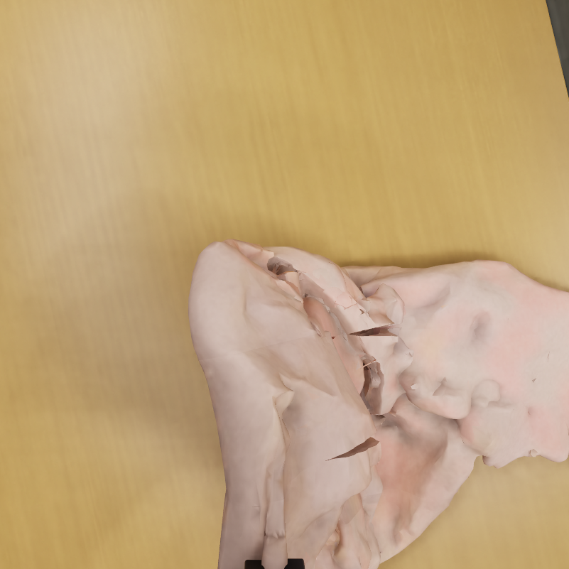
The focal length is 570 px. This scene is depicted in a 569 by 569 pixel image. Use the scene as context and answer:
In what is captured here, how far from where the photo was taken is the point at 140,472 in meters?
0.380

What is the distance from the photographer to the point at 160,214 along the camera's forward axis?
1.247ft

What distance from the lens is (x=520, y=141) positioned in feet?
1.291

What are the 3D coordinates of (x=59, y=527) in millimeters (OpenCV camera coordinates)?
(-150, 161, 377)

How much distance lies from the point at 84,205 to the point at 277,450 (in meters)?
0.244

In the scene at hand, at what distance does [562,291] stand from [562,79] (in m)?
0.149

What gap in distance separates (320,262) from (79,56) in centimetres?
22.5

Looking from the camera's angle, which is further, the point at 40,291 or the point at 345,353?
the point at 40,291

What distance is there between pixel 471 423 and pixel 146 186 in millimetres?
252

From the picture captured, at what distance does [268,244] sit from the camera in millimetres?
384

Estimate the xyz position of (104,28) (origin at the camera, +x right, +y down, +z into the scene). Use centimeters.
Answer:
(-12.3, -17.5, 37.8)

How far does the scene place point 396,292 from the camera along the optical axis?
0.339 metres

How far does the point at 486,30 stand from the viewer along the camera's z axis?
1.287ft

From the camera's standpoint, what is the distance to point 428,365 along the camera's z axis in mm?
334

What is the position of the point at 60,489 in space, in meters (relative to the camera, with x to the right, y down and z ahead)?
(-0.149, 0.136, 0.377)

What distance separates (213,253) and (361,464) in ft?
0.384

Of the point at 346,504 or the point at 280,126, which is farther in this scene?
the point at 280,126

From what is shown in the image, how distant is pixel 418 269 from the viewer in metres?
0.362

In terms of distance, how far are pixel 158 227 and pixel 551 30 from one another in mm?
304

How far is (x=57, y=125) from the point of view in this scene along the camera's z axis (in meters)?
0.376

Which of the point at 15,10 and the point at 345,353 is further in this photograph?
the point at 15,10
